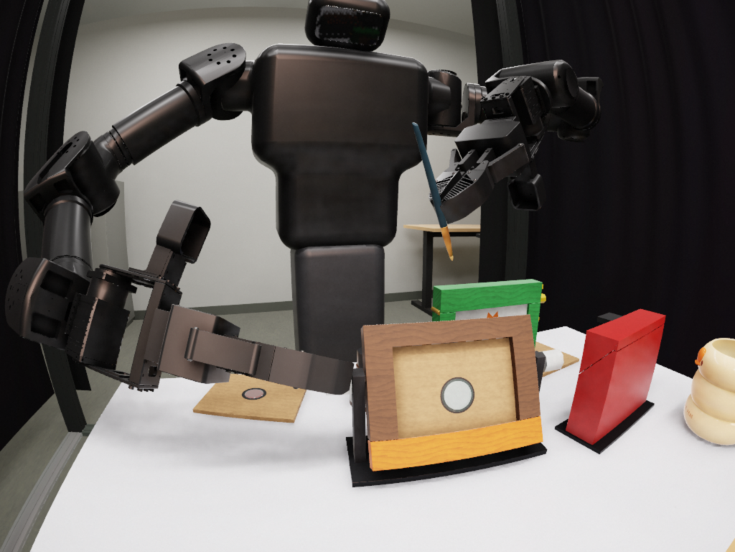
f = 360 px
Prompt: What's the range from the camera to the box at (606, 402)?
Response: The distance from the camera to the box at (606, 402) is 29 cm.

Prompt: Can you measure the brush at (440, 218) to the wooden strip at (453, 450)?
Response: The 3D distance between the brush at (440, 218) and the wooden strip at (453, 450) comes to 22 cm.

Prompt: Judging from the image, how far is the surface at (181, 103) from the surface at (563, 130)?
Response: The surface at (181, 103) and the surface at (563, 130) are 75 cm apart.

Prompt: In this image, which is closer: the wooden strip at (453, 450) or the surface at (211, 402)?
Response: Of the wooden strip at (453, 450) and the surface at (211, 402), the one in front from the camera's view is the wooden strip at (453, 450).

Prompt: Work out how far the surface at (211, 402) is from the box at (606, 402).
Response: The vector from the surface at (211, 402) to the box at (606, 402) has a length of 44 cm.

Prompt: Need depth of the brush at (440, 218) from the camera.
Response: The distance from the camera to the brush at (440, 218) is 36 cm.

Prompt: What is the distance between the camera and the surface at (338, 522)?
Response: Looking through the camera, the surface at (338, 522) is about 24 cm away.

